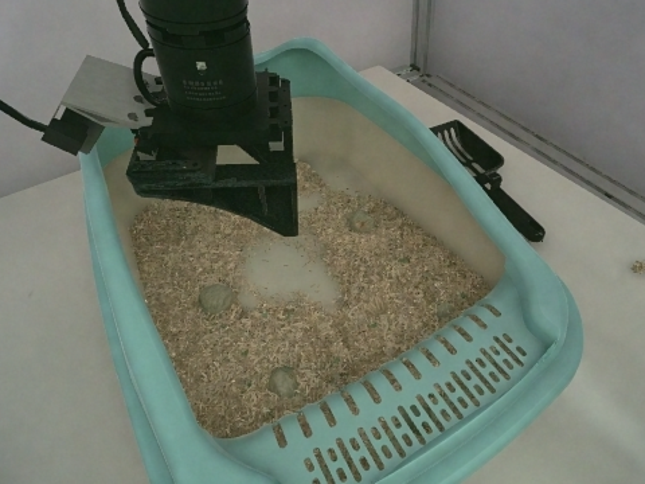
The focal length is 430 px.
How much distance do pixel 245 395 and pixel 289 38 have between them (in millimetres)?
562

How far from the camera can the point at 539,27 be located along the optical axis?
596 millimetres

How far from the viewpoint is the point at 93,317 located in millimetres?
474

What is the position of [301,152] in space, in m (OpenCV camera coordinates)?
(-0.027, -0.126, 0.612)

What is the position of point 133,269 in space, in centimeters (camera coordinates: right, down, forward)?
(-19.2, 2.8, 46.5)

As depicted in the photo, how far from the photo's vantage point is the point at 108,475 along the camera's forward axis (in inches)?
14.34

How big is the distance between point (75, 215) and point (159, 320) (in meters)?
0.249

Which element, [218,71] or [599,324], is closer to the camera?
[218,71]

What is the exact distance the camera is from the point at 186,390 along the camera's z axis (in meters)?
0.383

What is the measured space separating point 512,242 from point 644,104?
0.361m

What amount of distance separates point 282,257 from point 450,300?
0.199 meters

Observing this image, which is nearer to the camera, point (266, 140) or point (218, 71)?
point (218, 71)

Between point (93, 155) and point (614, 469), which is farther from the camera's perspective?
point (93, 155)

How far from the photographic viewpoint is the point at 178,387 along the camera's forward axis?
0.908 ft

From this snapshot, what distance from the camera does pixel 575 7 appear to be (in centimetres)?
53.8

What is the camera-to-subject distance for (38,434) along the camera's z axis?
395mm

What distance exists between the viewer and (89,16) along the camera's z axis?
564 mm
